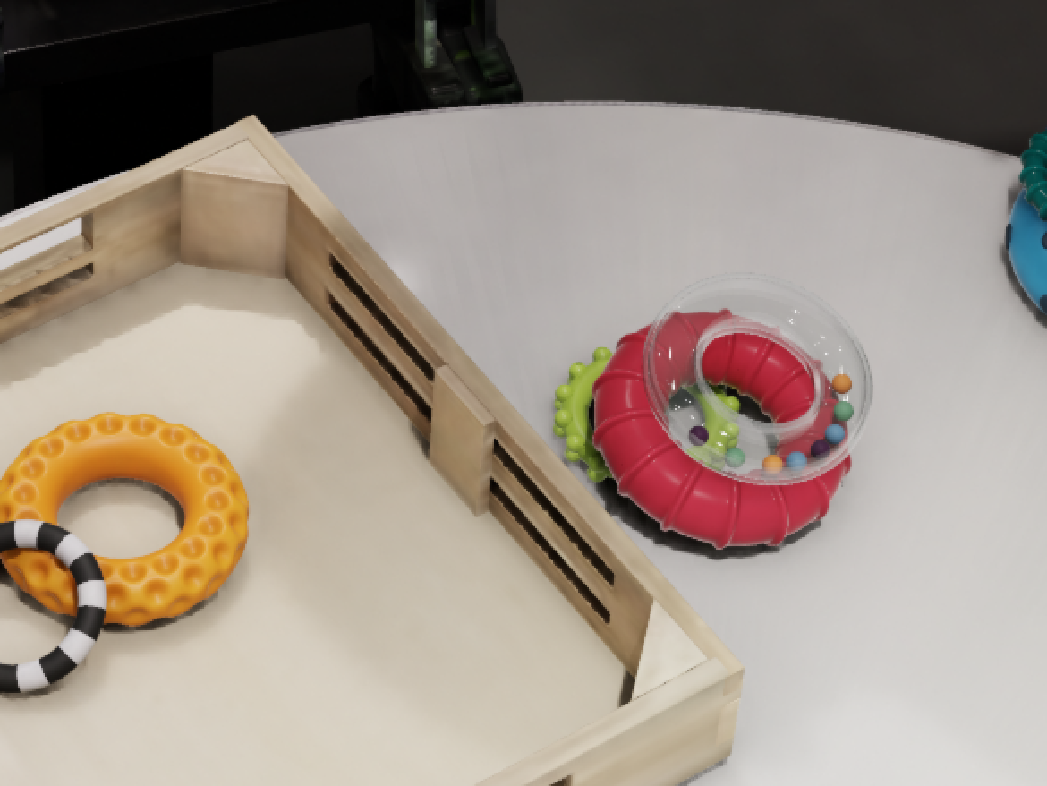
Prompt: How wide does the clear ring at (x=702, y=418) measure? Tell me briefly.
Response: Somewhere near 0.08 m.

